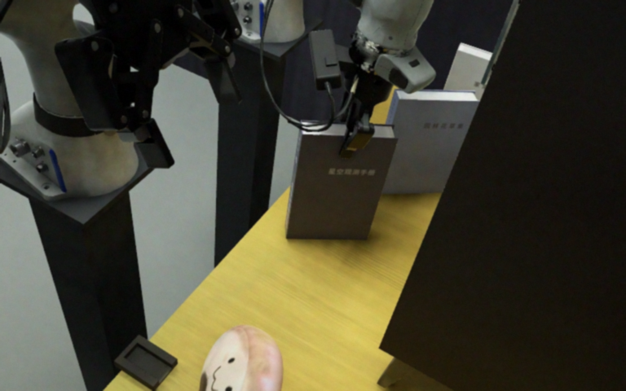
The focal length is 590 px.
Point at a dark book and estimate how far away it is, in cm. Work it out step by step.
Pixel: (314, 201)
Endpoints: (292, 174), (383, 188)
Apparent span = √((383 − 292)² + (188 − 174)²) = 92 px
Real span ≈ 16.7 cm
Distance from the camera = focal length × real span ÷ apparent span = 590 × 16.7 ÷ 92 = 107.1 cm
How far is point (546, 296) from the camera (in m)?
0.650
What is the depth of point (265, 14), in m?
0.959
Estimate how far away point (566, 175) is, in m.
0.552
